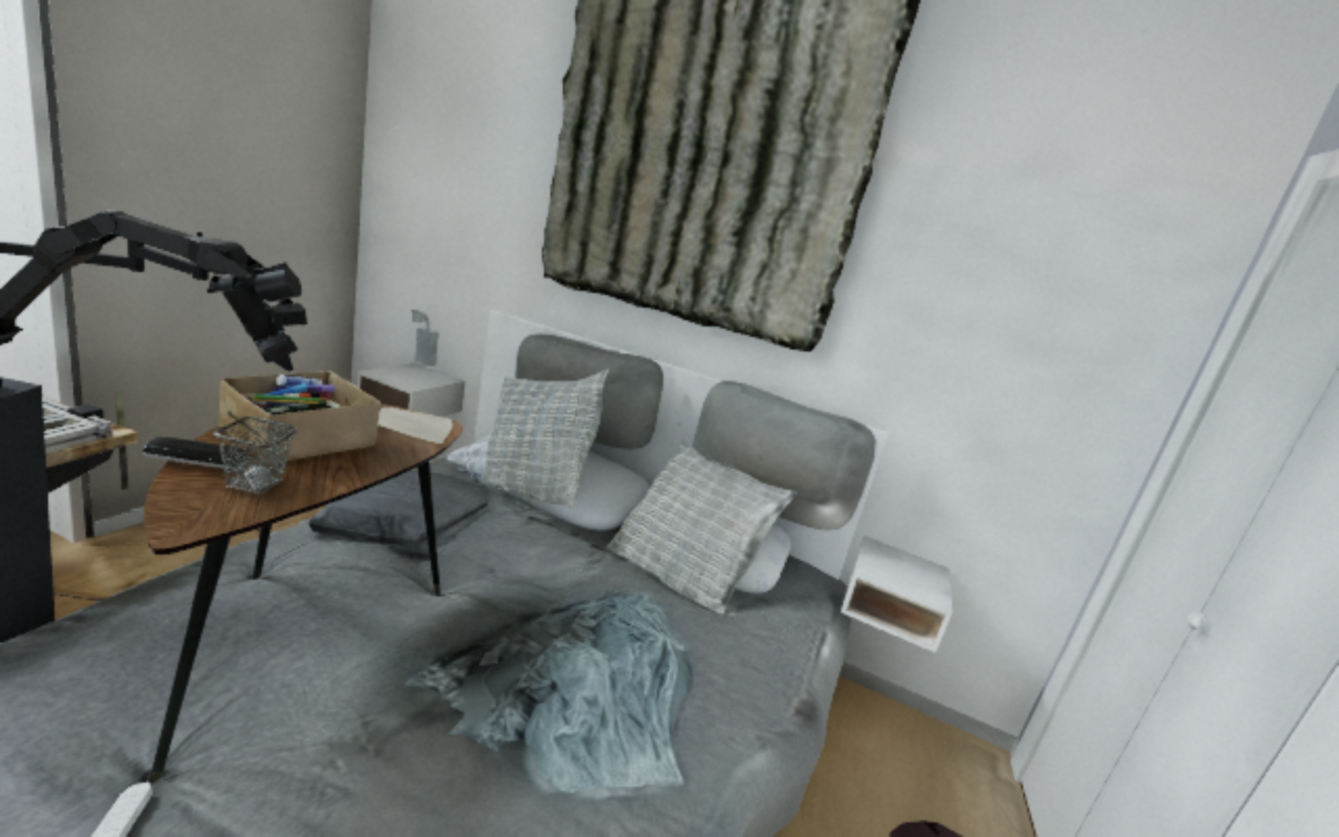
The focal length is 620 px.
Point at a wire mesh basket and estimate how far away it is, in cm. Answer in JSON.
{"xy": [239, 484], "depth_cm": 110.4}
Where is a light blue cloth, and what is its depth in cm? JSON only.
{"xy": [542, 685], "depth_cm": 136.9}
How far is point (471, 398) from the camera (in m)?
2.856
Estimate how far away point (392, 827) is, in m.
1.047
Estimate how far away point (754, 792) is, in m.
1.319
